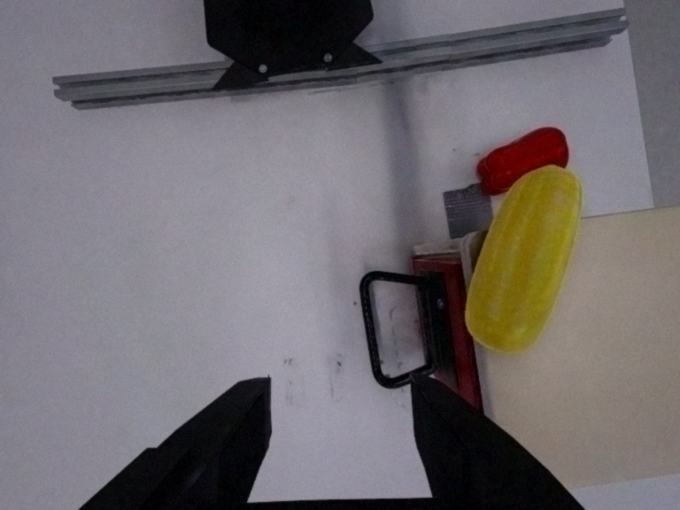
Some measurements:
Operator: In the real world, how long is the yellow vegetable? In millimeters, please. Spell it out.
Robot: Eighty-seven millimetres
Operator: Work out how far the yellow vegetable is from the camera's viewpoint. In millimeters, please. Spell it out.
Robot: Eighty-seven millimetres
